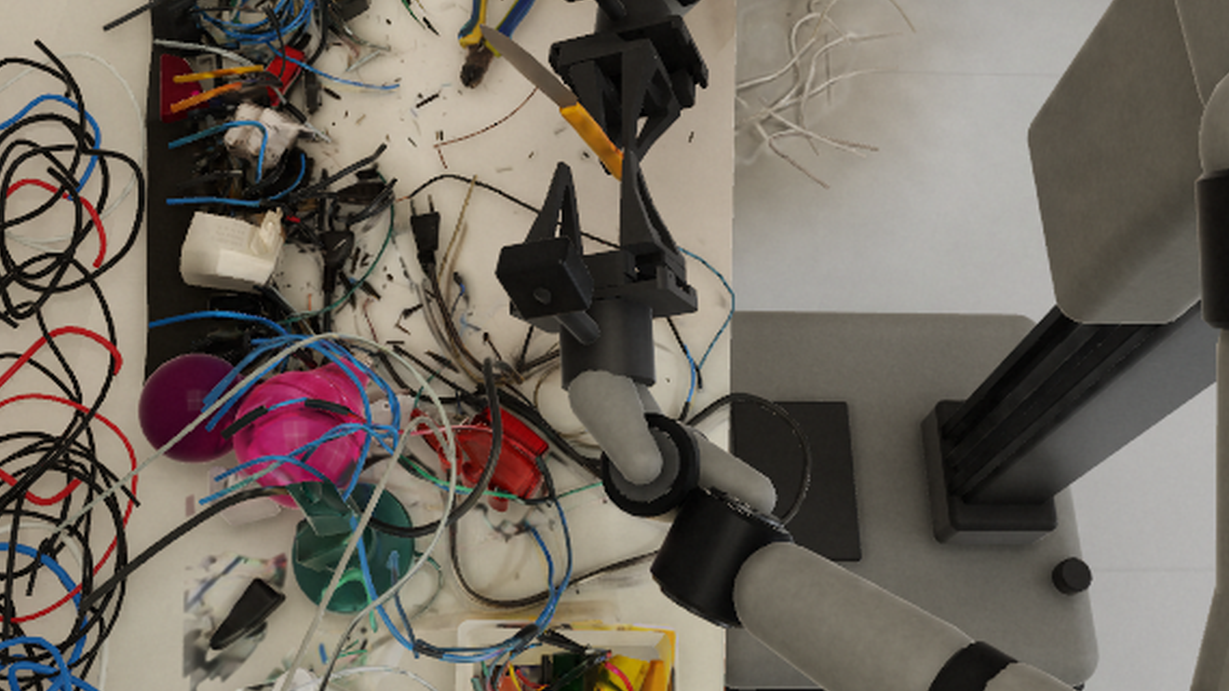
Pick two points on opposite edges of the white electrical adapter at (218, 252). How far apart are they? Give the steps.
Actual size ≈ 7.8 cm
Endpoints: (181, 255), (284, 249)
Size in the image = sqrt((284 - 181)^2 + (255 - 249)^2) = 103 px
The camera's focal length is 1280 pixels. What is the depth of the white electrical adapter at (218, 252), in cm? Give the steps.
Depth = focal length * actual size / size in the image = 1280 * 7.8 / 103 = 96.9 cm
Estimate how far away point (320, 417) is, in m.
0.90
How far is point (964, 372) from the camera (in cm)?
166.7
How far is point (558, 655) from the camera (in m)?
0.88
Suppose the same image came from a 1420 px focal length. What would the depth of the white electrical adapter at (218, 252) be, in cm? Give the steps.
Depth = focal length * actual size / size in the image = 1420 * 7.8 / 103 = 107.5 cm
